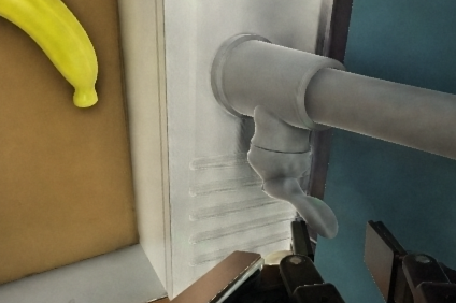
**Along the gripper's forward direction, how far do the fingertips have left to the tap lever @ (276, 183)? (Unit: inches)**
Approximately 1.3in.

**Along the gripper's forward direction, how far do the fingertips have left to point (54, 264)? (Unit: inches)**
Approximately 3.9in.

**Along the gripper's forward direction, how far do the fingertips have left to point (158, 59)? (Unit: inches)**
Approximately 2.5in.

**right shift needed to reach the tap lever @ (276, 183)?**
no

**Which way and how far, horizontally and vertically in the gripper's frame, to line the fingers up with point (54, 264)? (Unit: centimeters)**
Shift 20.2cm left and 6.8cm down.

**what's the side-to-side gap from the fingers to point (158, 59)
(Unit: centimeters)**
Around 9.4cm left.

